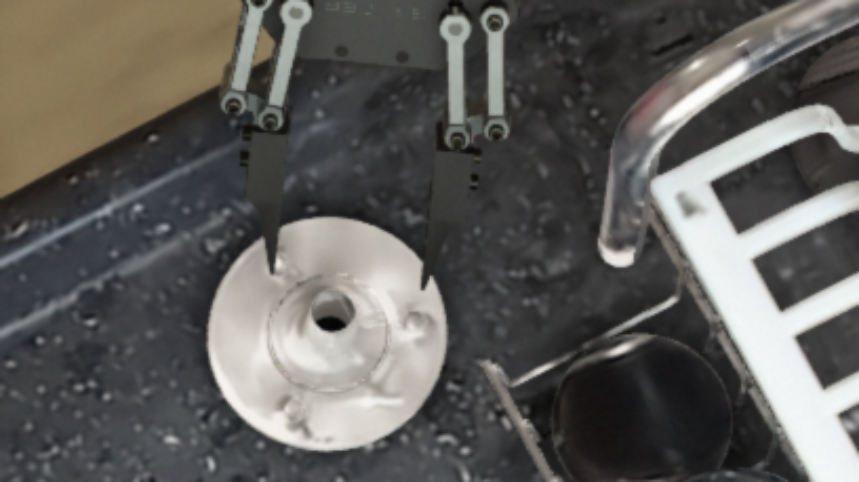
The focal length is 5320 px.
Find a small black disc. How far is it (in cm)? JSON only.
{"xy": [609, 445], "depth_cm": 180.6}
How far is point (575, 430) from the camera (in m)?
1.81
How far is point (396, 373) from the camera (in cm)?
182.8
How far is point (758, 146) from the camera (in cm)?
175.4
